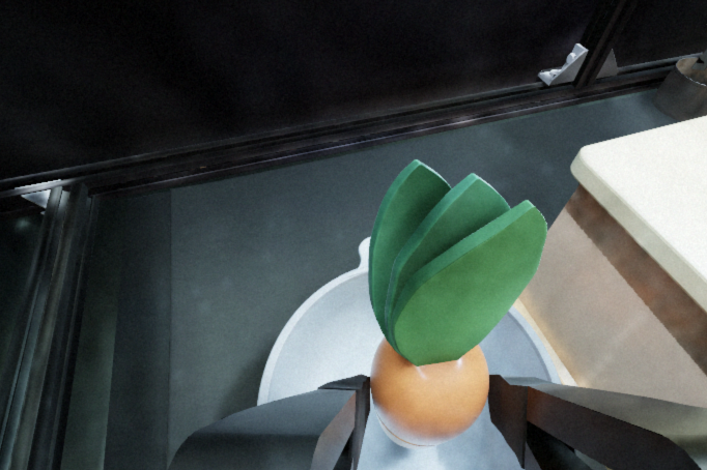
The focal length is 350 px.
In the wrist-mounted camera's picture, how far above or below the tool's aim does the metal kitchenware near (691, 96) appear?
Up 15.4 cm.
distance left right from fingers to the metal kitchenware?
Right 26.8 cm.
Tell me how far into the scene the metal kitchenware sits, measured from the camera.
About 31.5 cm.
